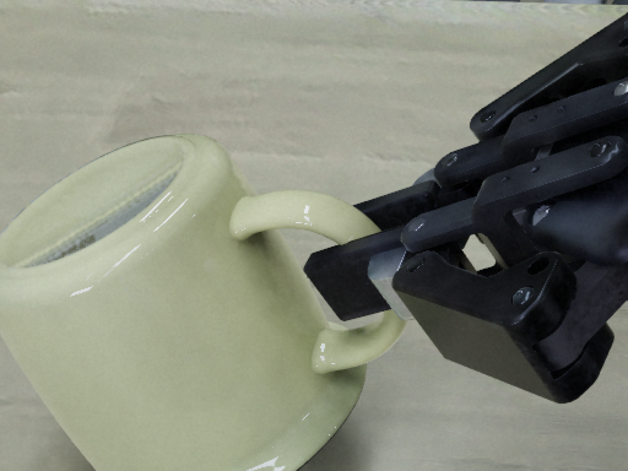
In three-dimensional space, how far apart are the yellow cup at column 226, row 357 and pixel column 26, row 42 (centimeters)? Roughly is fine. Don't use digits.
Thirty-two centimetres
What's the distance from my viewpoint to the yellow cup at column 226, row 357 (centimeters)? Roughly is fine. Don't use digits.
Forty-four centimetres
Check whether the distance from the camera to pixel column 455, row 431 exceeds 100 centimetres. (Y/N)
N
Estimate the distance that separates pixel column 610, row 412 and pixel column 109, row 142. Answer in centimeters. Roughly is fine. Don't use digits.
Twenty-five centimetres
